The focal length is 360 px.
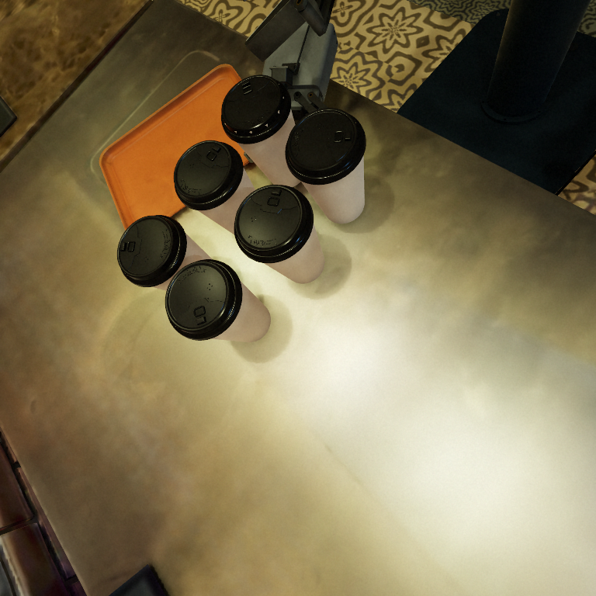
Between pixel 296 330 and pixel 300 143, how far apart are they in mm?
237

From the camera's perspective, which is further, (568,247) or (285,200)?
(568,247)

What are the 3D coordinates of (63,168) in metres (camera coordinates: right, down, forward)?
(-0.473, -0.261, 0.723)

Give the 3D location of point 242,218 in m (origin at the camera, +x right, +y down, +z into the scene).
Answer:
(-0.061, -0.087, 0.393)

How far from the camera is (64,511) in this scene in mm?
525

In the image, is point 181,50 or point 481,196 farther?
point 181,50

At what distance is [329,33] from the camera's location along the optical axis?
19.85 inches

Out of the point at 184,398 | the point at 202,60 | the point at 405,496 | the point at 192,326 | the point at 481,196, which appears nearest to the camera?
the point at 192,326

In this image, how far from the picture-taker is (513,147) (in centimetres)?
101.6

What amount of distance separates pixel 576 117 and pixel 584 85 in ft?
0.342

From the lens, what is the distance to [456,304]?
0.444 m

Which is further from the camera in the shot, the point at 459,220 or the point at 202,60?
the point at 202,60

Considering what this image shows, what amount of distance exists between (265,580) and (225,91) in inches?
29.44

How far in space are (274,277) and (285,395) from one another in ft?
0.551

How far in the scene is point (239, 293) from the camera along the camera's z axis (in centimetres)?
38.1

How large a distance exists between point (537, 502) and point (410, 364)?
18.4 cm

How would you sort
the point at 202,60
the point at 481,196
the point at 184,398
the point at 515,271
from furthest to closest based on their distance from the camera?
the point at 202,60, the point at 184,398, the point at 481,196, the point at 515,271

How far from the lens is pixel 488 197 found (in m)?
0.466

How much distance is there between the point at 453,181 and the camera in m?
0.485

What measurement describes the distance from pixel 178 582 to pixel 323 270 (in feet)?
1.457

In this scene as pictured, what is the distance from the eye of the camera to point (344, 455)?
436 mm

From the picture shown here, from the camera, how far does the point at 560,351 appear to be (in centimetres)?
40.0

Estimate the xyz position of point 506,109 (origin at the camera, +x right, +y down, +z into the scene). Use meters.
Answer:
(0.587, -0.532, 1.010)
